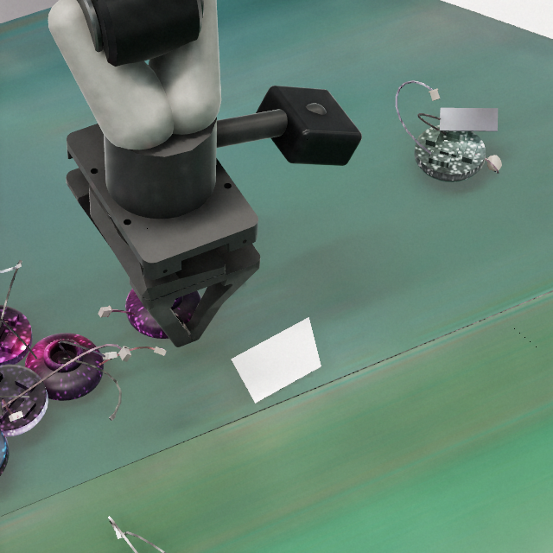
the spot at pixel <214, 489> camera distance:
103 centimetres
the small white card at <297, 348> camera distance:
109 centimetres
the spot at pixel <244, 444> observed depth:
105 centimetres
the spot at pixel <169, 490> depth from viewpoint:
103 centimetres
